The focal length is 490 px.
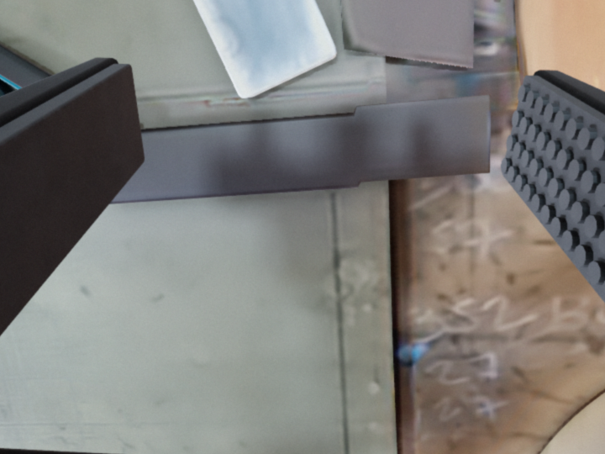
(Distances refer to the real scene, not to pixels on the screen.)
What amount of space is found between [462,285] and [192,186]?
7.82 inches

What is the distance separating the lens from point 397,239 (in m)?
0.340

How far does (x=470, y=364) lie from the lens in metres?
0.365

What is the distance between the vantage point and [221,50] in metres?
0.264

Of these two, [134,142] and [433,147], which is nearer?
[134,142]

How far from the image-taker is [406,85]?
0.309m

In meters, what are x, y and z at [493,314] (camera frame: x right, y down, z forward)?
(0.137, 0.063, 0.352)

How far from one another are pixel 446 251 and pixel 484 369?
0.321ft

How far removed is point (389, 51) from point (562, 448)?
307 mm

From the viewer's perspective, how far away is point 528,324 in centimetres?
35.2

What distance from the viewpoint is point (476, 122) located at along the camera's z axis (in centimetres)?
28.0

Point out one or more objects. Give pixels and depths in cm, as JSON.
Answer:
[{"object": "dark straightedge bar", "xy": [378, 155], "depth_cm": 28.8}]

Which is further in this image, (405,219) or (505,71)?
(405,219)

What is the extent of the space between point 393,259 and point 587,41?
178mm

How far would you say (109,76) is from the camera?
0.083 meters

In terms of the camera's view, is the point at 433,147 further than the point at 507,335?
No

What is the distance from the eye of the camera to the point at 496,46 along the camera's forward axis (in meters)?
0.299

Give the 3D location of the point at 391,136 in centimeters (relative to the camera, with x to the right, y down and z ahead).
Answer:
(5.2, -5.3, 28.5)
